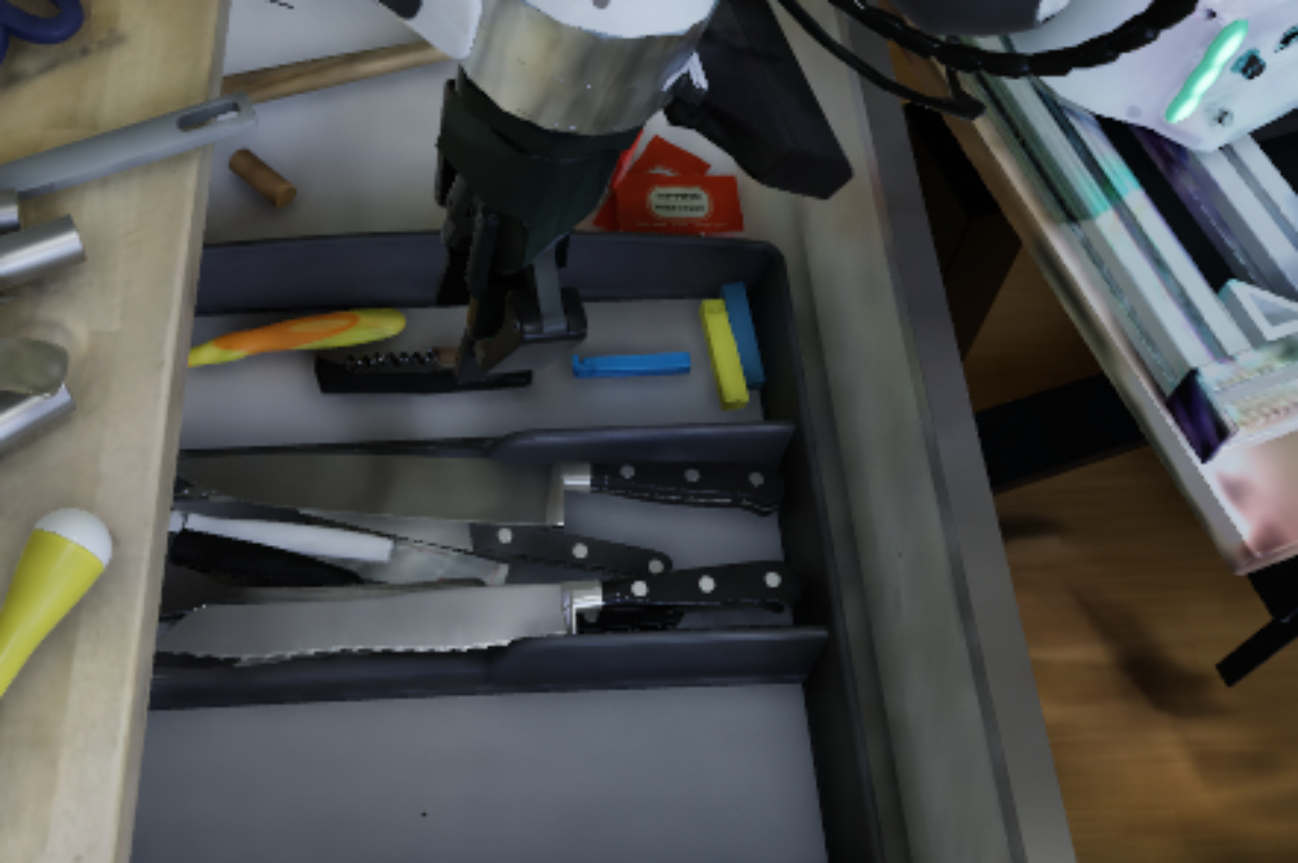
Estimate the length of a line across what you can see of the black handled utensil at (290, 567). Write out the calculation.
Actual size: about 9.6 cm
Edges: (173, 544), (363, 582)
Apparent size = sqrt((363 - 173)^2 + (582 - 544)^2) = 194 px
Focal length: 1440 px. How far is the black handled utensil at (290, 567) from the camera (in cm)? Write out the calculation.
Distance from the camera = focal length * actual size / apparent size = 1440 * 9.6 / 194 = 71.3 cm
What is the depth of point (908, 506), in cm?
65.0
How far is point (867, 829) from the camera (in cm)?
62.3
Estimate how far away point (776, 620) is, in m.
0.713
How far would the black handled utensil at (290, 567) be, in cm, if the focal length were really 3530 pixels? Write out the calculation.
Distance from the camera = focal length * actual size / apparent size = 3530 * 9.6 / 194 = 174.7 cm
